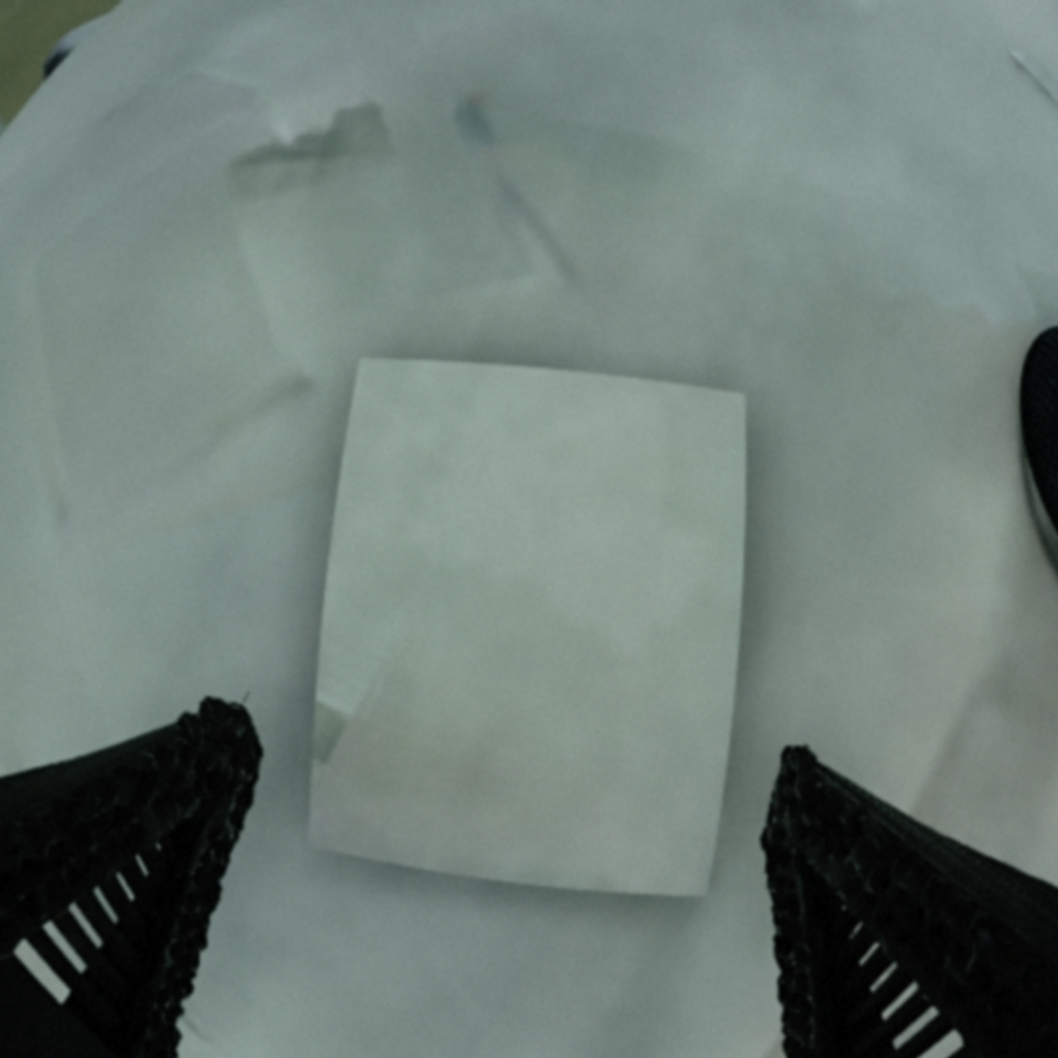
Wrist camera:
the white rectangular block near (544, 637) how wide
Answer in cm. Answer in JSON.
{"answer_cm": 7.8}
What is the true 3D distance from the white rectangular block near (544, 637) to the black mesh pen holder near (1057, 400) (cm)? Answer in JSON.
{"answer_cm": 14.4}
Range to the white rectangular block near (544, 637) (cm)? Answer in JSON.
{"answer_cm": 10.9}
